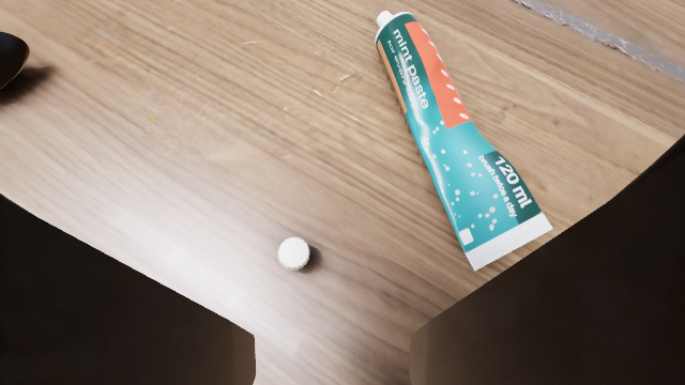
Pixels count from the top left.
Work out how far the point at column 152, row 28 is from the camera's viewpoint. Give it in cm. Somewhere near 20.6cm.
I'd like the distance from the camera to the point at column 298, row 75. Give it in cm. Looks like 20.4cm.
dist the point at column 477, row 233 to the point at column 612, row 274? Give it in cm. About 16.1cm apart.
Which of the point at column 593, row 104 and the point at column 612, row 274 is the camera farther from? It would be the point at column 593, row 104.
Tell me the distance from the viewpoint to the point at column 589, row 171. Give it in cm. The depth is 19.8cm.
